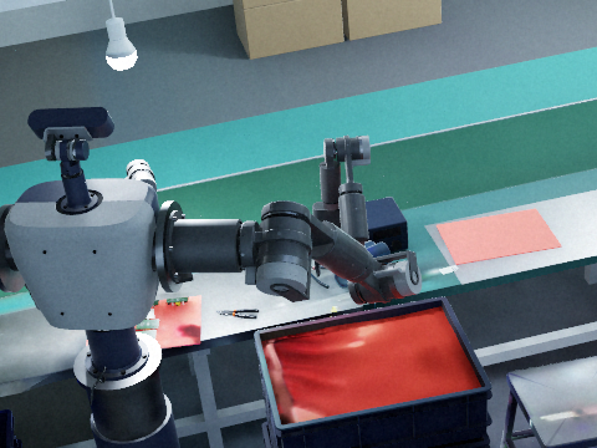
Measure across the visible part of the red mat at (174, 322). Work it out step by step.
Physical size ~ 10.5 cm
Edges: (159, 324), (201, 319)
Size in the image = sqrt((201 - 159)**2 + (324 - 319)**2) = 42 px
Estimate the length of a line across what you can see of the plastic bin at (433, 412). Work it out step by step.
Physical size ~ 46.1 cm
Edges: (266, 403), (481, 363)
Size in the image = sqrt((481 - 266)**2 + (403 - 363)**2) = 219 px
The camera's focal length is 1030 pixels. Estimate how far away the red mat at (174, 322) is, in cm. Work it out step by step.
Depth = focal length * physical size / size in the image = 1030 * 10.5 / 42 = 257.5 cm
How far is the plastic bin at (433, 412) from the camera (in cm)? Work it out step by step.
Depth = focal length * physical size / size in the image = 1030 * 46.1 / 219 = 216.8 cm
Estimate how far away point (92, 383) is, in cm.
211.7
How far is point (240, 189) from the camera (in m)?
3.09
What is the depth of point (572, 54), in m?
3.58
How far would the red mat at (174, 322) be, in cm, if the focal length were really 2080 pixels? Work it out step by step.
Depth = focal length * physical size / size in the image = 2080 * 10.5 / 42 = 520.0 cm
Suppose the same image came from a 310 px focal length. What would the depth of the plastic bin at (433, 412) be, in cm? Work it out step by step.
Depth = focal length * physical size / size in the image = 310 * 46.1 / 219 = 65.3 cm
